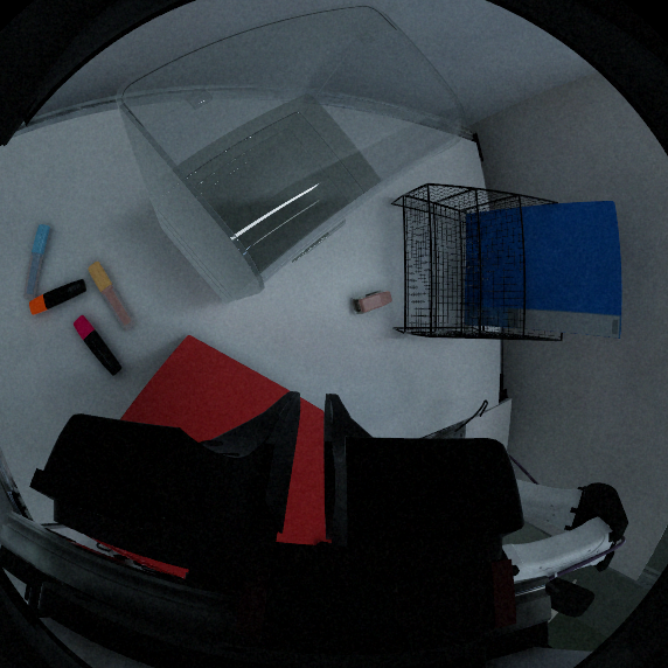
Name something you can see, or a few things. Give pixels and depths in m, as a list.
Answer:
- black wire mesh file rack [435,265]: 0.578 m
- clear container [266,166]: 0.168 m

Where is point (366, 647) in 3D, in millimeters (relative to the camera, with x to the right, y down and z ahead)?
(4, 33, 22)

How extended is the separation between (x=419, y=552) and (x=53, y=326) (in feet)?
1.80

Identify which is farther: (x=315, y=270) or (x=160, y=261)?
(x=315, y=270)

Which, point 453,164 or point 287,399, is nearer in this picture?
point 287,399

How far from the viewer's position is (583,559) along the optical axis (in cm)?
26.0

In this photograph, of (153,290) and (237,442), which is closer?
(237,442)

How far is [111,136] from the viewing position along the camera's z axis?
0.36 m

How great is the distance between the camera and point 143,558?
0.15m

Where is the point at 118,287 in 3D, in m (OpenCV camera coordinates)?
(-0.320, -0.074, 0.397)

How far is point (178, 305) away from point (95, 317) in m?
0.14

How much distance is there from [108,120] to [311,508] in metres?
0.65

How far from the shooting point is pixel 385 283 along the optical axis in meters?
0.58

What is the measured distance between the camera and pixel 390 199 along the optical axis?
22.63 inches

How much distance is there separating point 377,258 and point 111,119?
21.45 inches

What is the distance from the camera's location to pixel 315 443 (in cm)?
39.7

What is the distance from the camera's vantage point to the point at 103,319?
0.39 m

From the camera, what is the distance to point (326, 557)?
0.03m
